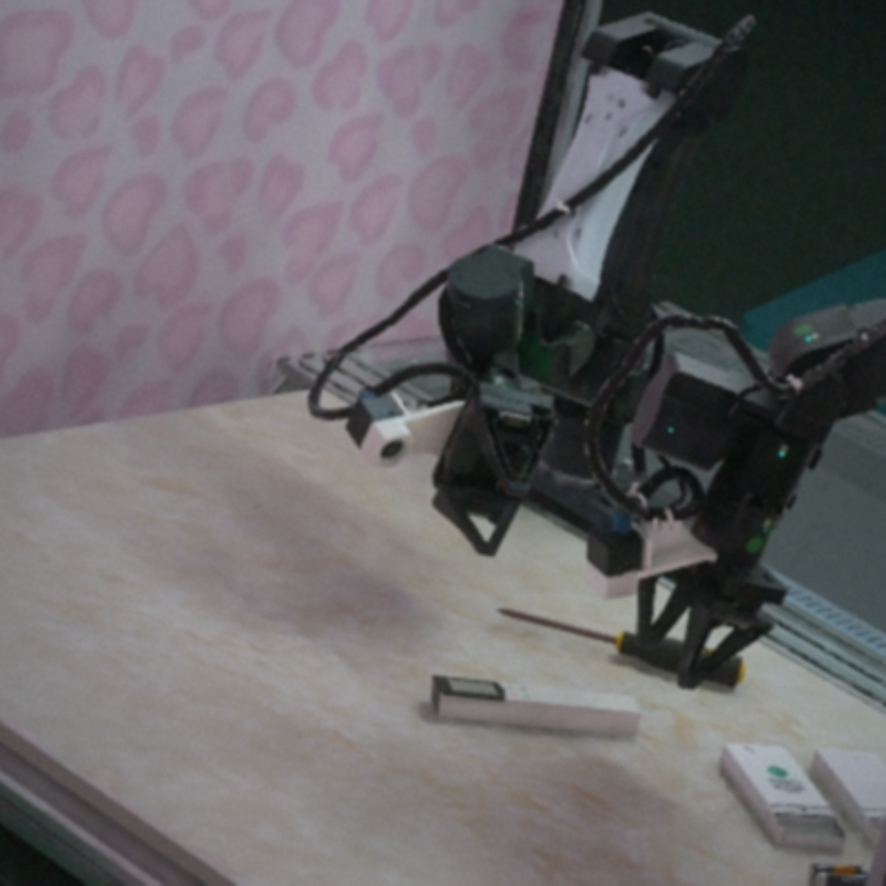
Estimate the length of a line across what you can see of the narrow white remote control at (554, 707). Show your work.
Physical size ≈ 16.1 cm
Edges: (432, 695), (639, 716)
Size in the image = √((639 − 432)² + (716 − 695)²) = 208 px
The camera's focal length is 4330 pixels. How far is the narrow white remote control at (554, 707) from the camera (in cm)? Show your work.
Distance = focal length × physical size / size in the image = 4330 × 16.1 / 208 = 335.2 cm
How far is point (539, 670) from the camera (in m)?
3.344
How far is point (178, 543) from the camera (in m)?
3.409
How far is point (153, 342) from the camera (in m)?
3.721
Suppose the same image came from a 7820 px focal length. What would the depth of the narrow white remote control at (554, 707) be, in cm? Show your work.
Distance = focal length × physical size / size in the image = 7820 × 16.1 / 208 = 605.3 cm
